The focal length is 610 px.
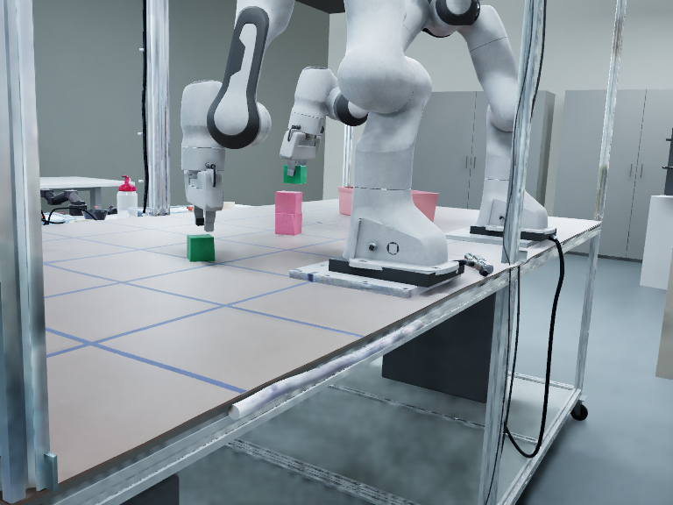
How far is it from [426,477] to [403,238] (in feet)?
3.37

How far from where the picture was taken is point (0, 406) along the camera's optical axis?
40.5cm

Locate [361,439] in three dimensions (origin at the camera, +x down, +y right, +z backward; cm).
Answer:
(62.6, 8.4, -205.4)

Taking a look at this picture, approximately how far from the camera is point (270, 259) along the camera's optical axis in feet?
4.38

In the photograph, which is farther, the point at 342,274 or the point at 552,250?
the point at 552,250

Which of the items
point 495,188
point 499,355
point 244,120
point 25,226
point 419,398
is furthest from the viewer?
point 419,398

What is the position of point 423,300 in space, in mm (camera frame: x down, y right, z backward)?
(80, 146, -1030)

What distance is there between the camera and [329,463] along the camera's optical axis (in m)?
1.89

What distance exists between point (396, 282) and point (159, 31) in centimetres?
130.3

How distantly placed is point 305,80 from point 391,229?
68.8cm

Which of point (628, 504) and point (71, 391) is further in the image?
point (628, 504)

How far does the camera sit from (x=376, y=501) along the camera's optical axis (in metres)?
1.68

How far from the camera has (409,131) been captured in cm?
113.3

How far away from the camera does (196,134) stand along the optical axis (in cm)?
121.6

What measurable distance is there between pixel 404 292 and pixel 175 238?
0.77 m

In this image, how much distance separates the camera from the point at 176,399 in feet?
1.95

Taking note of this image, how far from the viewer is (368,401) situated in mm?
2371
